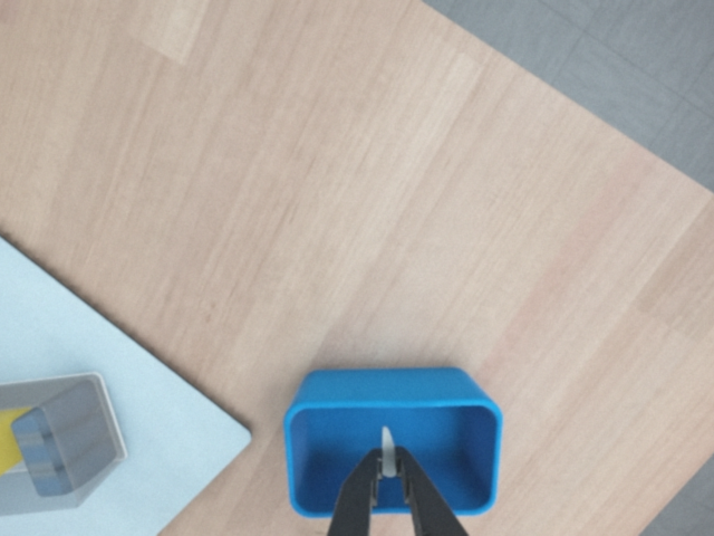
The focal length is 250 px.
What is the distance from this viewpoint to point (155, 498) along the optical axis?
0.151 meters

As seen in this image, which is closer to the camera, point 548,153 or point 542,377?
point 548,153

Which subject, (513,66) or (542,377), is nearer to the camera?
(513,66)

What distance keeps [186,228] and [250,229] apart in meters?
0.033

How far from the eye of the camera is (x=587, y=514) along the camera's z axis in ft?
0.530

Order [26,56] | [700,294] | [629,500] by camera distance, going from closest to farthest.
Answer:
1. [26,56]
2. [700,294]
3. [629,500]

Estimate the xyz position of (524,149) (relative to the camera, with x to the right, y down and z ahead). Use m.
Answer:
(0.081, -0.058, 0.124)

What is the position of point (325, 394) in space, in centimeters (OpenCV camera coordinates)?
(-1.5, 5.8, 11.7)

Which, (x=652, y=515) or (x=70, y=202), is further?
(x=652, y=515)

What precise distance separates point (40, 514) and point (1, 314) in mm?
127

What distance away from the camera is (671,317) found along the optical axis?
0.139 metres

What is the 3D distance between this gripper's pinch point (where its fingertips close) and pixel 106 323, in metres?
0.146

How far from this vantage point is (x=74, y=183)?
0.411ft

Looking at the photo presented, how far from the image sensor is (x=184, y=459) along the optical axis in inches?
5.78

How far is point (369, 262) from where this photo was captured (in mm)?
133

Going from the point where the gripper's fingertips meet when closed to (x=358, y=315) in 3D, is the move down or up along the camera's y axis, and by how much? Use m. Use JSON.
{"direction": "up", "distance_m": 0.062}

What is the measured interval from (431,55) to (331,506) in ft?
0.718

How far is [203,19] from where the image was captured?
114 millimetres

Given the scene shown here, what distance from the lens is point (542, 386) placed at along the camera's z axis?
5.75 inches

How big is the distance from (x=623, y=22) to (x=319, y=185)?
49.35 inches

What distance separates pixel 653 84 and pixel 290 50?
126.6 cm

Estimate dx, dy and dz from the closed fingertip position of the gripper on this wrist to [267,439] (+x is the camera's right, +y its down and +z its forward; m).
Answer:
(-0.055, 0.014, 0.027)

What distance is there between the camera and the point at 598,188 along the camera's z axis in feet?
0.418

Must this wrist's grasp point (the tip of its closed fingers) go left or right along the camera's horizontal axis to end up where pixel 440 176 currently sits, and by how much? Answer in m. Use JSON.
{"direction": "right", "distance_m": 0.039}

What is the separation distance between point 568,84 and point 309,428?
1158 millimetres

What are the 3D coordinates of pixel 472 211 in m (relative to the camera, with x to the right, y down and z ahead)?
(0.058, -0.029, 0.129)

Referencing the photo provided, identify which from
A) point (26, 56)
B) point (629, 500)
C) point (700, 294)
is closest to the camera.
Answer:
point (26, 56)
